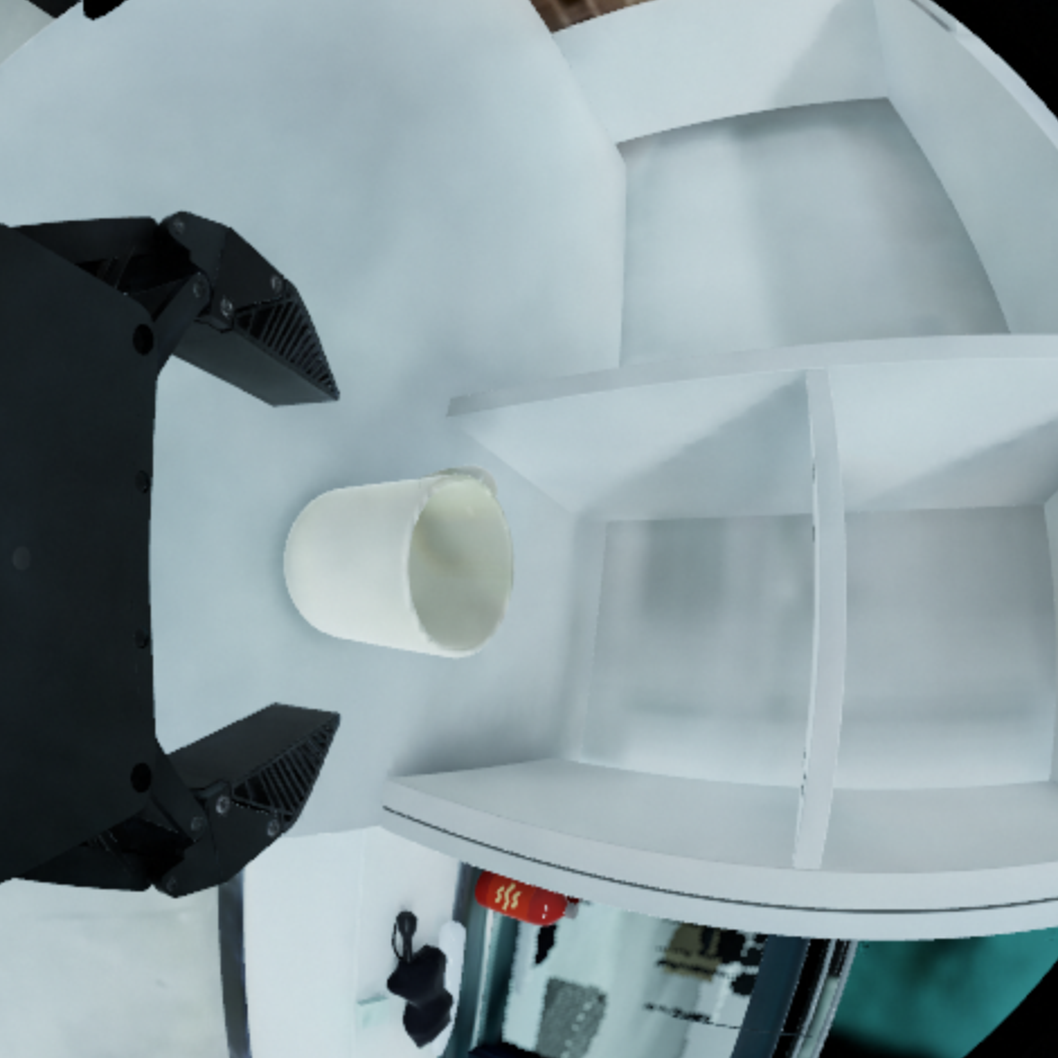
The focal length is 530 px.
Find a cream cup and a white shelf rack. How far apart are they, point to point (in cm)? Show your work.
Cream cup: at (455, 579), depth ≈ 28.4 cm
White shelf rack: at (757, 442), depth ≈ 34.5 cm
Difference in the image plane ≈ 21.7 cm
Depth difference = 34.5 - 28.4 = 6.1 cm
Distance = √(difference in the image plane² + depth difference²) = √(21.7² + 6.1²) = 22.5 cm
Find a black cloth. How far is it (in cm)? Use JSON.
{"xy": [422, 1023], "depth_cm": 63.9}
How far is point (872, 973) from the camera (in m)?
0.651
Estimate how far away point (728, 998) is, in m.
0.642
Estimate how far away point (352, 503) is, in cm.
23.5
